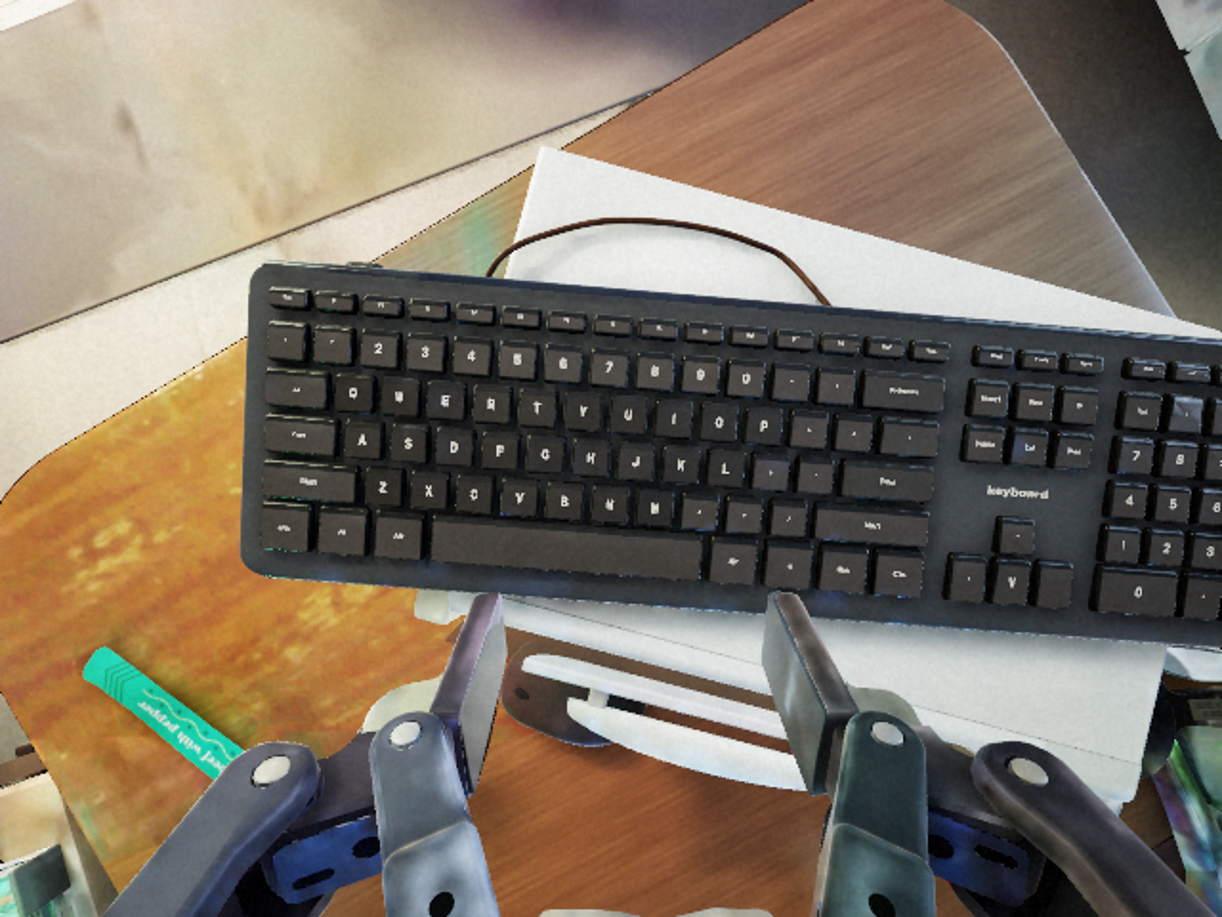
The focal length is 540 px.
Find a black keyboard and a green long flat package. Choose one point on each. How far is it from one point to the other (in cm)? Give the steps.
Black keyboard: at (932, 518), depth ~ 23.7 cm
Green long flat package: at (218, 751), depth ~ 43.7 cm
Offset across the image ~ 50.1 cm
Depth offset = 43.7 - 23.7 = 20.0 cm
Distance = sqrt(offset across the image**2 + depth offset**2) = sqrt(50.1**2 + 20.0**2) = 53.9 cm
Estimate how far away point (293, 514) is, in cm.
23.1
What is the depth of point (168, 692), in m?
0.45
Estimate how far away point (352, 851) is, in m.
0.09
